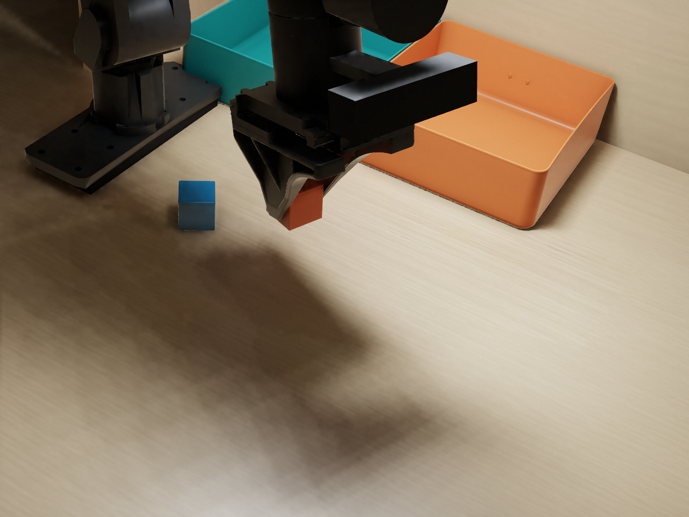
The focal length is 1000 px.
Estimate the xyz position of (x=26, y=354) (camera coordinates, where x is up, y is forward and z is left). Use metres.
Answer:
(-0.067, 0.697, 0.223)

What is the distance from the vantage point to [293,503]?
24.60 inches

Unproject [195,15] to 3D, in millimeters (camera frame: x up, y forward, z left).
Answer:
(266, 1090, 164)

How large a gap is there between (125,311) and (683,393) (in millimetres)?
416

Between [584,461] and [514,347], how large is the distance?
11.0 centimetres

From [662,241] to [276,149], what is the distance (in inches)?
15.88

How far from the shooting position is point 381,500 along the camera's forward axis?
63.3 centimetres

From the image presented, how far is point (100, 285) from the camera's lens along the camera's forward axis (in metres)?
0.757

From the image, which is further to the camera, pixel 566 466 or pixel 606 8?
pixel 606 8

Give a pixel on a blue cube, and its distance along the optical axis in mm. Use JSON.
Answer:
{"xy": [196, 213], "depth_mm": 805}

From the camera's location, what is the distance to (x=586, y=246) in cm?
85.2

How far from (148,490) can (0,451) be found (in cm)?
10.0

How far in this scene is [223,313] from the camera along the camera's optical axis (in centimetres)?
74.7

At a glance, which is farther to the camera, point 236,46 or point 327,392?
point 236,46

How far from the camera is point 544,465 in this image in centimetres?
66.7

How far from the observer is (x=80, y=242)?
79.3 cm

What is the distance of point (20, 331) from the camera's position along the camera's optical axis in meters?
0.713

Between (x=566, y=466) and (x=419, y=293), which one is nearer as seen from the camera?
(x=566, y=466)
